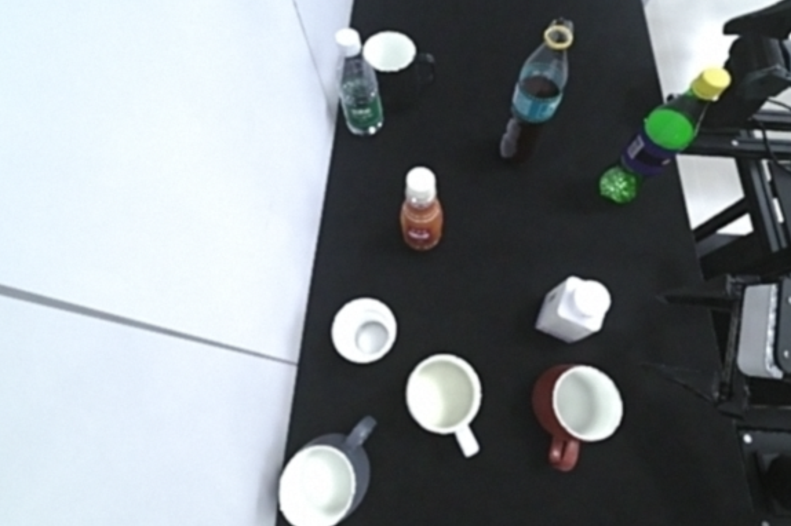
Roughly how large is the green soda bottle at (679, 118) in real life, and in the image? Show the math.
Real size ≈ 22.9 cm
Edge pixels: (602, 196), (726, 72)
Size in pixels = √((726 − 602)² + (196 − 72)²) = 175 px
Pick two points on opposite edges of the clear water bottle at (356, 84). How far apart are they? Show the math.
Real size ≈ 16.9 cm
Edge pixels: (346, 29), (367, 136)
Size in pixels = √((367 − 346)² + (136 − 29)²) = 109 px
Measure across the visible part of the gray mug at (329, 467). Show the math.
Real size ≈ 8.3 cm
Edge pixels: (315, 439), (351, 510)
Size in pixels = √((351 − 315)² + (510 − 439)²) = 80 px
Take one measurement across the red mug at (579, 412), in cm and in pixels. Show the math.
Real size ≈ 9.9 cm
Edge pixels: (541, 424), (620, 400)
Size in pixels = √((620 − 541)² + (424 − 400)²) = 83 px
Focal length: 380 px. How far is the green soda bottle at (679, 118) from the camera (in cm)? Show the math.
Depth = focal length × real size ÷ size in pixels = 380 × 22.9 ÷ 175 = 49.7 cm
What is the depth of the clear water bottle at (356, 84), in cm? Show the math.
Depth = focal length × real size ÷ size in pixels = 380 × 16.9 ÷ 109 = 58.9 cm
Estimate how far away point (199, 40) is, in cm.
28.7
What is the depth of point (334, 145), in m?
0.658
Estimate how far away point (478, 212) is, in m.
0.621
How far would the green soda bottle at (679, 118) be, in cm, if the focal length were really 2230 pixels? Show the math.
Depth = focal length × real size ÷ size in pixels = 2230 × 22.9 ÷ 175 = 291.8 cm
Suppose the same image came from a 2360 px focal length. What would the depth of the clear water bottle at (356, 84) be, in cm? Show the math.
Depth = focal length × real size ÷ size in pixels = 2360 × 16.9 ÷ 109 = 365.9 cm
